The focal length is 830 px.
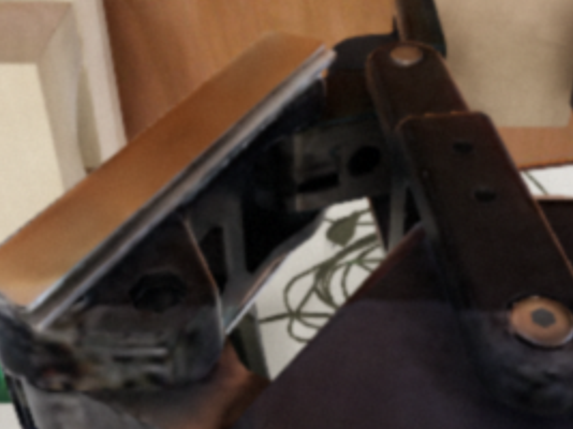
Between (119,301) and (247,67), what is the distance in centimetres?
4.2

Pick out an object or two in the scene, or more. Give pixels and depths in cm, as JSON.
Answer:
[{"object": "wooden block", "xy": [93, 82], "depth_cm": 19.8}]

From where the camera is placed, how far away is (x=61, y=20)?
0.17 m

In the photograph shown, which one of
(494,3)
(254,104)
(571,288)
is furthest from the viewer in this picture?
(494,3)

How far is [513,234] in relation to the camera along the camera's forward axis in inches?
3.31

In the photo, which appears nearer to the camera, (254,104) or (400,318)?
(400,318)

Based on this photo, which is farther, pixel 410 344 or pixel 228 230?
pixel 228 230

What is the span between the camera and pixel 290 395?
7.8 cm

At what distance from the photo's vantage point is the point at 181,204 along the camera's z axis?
9.6 cm

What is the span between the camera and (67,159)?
0.592ft

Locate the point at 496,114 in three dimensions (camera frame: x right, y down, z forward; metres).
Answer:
(0.040, -0.019, 0.156)

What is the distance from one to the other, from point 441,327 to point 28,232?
43 mm

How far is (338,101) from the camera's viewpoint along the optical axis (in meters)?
0.12

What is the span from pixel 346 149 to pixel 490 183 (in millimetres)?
34

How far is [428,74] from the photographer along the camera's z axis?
117 millimetres

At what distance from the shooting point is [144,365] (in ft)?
0.28

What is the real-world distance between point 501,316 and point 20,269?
1.82 inches

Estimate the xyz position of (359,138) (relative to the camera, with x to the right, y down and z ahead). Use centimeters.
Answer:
(1.1, -1.1, 12.1)
